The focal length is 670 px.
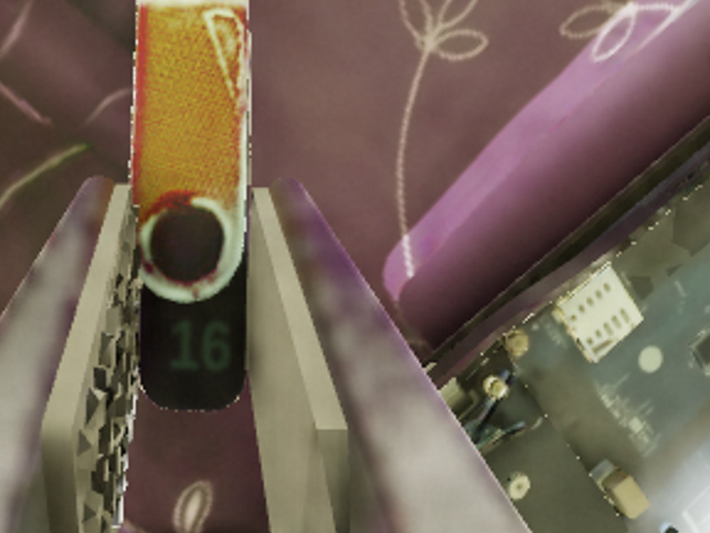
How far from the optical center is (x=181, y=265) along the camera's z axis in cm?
8.9

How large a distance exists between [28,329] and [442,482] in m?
0.031

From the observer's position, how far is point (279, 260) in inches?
2.61

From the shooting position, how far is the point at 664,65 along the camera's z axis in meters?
0.190

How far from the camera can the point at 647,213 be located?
17.4cm

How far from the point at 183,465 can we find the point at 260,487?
0.020 m

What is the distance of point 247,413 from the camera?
15.8 cm

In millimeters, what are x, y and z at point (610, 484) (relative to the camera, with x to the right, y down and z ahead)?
(56, 51, 176)

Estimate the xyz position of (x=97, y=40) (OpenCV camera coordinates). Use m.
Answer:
(-0.055, -0.048, 0.134)

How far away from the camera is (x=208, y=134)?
0.093 m

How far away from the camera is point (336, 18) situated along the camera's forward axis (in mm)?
155

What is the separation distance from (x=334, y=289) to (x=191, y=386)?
37mm

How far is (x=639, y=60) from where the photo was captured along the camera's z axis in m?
0.187

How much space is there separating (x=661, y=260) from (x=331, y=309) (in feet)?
0.458
